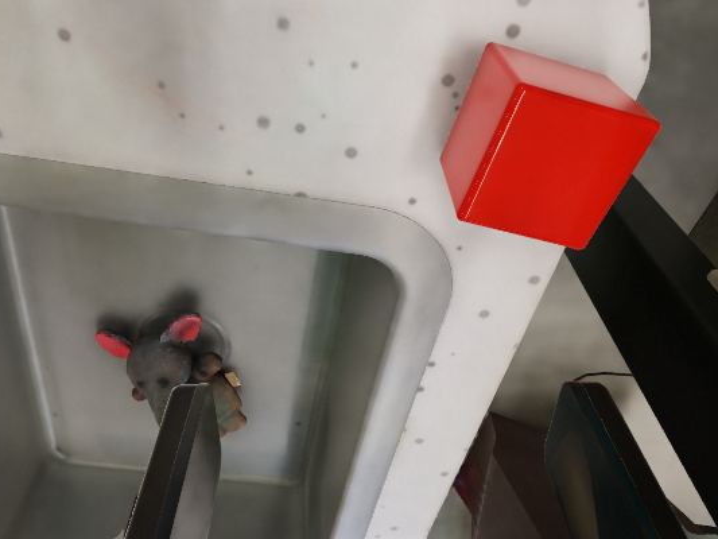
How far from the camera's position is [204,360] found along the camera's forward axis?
0.860ft

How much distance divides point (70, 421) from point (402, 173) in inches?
10.04

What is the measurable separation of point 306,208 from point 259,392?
17.0 centimetres

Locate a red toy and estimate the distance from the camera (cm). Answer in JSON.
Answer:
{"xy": [558, 146], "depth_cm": 11.1}

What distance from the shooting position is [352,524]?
0.239 meters

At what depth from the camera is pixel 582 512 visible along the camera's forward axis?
94 millimetres

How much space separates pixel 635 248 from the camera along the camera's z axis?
0.465 m

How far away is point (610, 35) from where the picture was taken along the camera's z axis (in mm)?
128

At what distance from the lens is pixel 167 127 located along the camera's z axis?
137 millimetres

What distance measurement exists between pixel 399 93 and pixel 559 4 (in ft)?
0.123

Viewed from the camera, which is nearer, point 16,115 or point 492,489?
point 16,115

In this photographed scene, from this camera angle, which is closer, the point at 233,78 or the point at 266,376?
the point at 233,78

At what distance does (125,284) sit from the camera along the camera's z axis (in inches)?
9.94

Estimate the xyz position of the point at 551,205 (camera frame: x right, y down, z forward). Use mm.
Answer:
(39, -13, 119)

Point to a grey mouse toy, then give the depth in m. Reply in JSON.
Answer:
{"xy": [146, 360], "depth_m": 0.250}

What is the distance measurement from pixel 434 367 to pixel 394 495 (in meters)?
0.072

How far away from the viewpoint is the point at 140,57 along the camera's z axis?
12.7 cm

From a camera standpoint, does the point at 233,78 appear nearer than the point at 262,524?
Yes

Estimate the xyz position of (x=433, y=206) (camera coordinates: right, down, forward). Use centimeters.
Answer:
(1.9, -1.6, 15.2)
